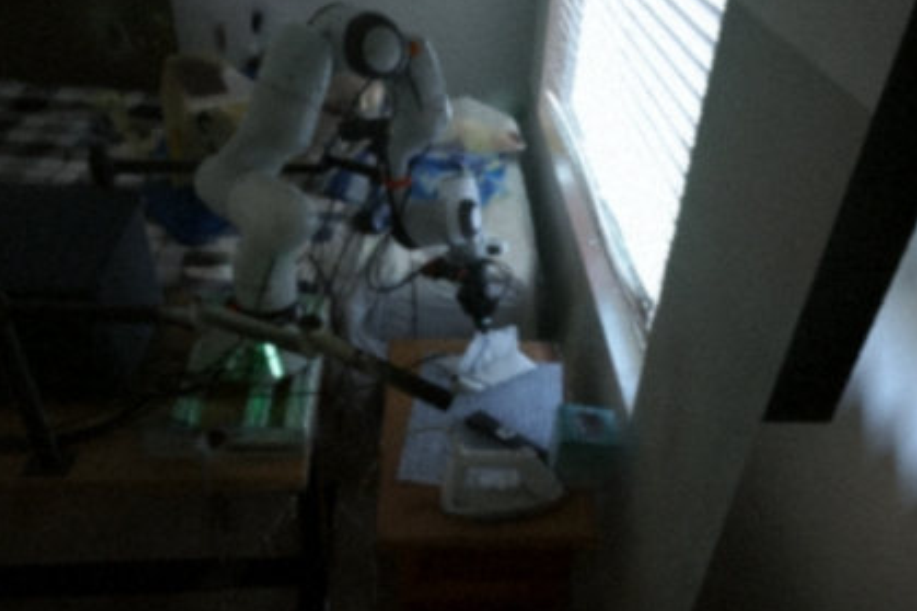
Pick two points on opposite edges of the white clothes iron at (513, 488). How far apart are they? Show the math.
Actual span ≈ 25.4 cm
Endpoints: (441, 473), (568, 500)
Span in the image = √((568 - 441)² + (500 - 473)²) = 130 px
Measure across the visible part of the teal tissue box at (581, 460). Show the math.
Actual span ≈ 16.6 cm
Endpoints: (577, 490), (589, 407)
Span in the image = √((589 - 577)² + (490 - 407)²) = 84 px
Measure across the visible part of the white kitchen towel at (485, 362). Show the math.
Actual span ≈ 12.0 cm
Endpoints: (474, 335), (494, 383)
Span in the image = √((494 - 474)² + (383 - 335)²) = 52 px
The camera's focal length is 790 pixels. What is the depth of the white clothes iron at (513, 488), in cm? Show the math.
Distance = focal length × actual span / span in the image = 790 × 25.4 / 130 = 154.4 cm
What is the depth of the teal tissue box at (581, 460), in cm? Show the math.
Distance = focal length × actual span / span in the image = 790 × 16.6 / 84 = 156.1 cm
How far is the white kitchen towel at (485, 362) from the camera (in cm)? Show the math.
Distance = focal length × actual span / span in the image = 790 × 12.0 / 52 = 182.3 cm
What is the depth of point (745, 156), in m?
1.044
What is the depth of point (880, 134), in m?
1.277
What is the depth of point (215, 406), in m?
1.512
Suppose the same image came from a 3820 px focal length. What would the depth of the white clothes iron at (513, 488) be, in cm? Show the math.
Distance = focal length × actual span / span in the image = 3820 × 25.4 / 130 = 746.4 cm
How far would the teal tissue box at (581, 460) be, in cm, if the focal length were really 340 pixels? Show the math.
Distance = focal length × actual span / span in the image = 340 × 16.6 / 84 = 67.2 cm
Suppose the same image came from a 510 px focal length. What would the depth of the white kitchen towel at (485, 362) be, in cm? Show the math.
Distance = focal length × actual span / span in the image = 510 × 12.0 / 52 = 117.7 cm
